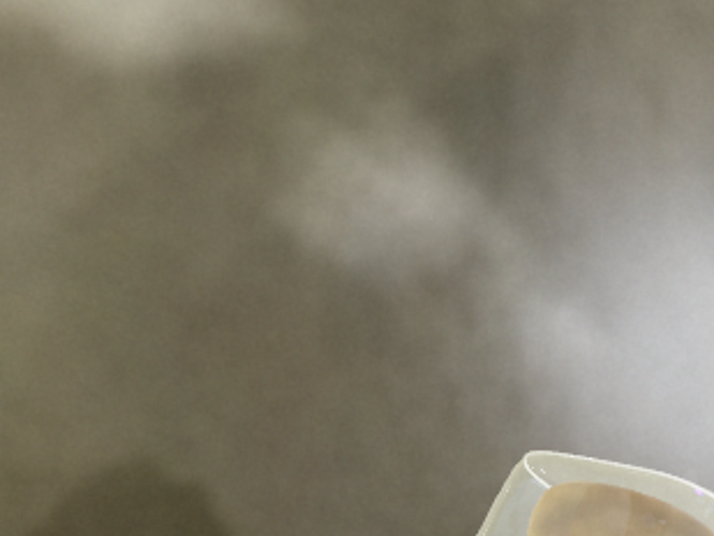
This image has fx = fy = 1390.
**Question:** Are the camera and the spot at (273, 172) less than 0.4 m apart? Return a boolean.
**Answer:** True

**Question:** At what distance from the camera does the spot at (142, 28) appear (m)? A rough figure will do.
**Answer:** 0.25

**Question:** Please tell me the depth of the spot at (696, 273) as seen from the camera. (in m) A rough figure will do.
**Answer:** 0.25

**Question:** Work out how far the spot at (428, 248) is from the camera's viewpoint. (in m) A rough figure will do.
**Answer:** 0.25

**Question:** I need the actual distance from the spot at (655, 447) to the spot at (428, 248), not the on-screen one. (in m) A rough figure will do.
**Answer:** 0.05

